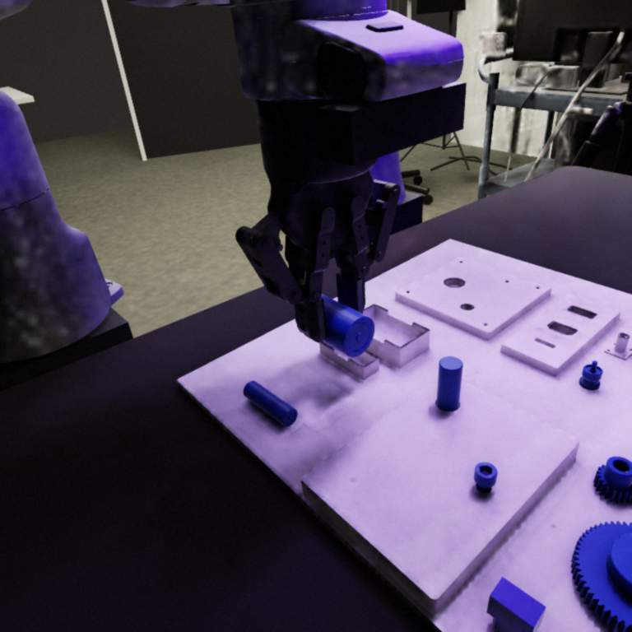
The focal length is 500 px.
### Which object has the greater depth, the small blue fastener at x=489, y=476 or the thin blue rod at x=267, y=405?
The thin blue rod.

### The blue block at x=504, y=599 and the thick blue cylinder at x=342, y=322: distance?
19.9 cm.

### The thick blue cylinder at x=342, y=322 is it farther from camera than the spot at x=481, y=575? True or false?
True.

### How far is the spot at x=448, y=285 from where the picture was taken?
51.6 cm.

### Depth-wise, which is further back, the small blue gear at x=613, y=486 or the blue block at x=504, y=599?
The small blue gear.

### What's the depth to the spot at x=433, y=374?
41.1 cm.

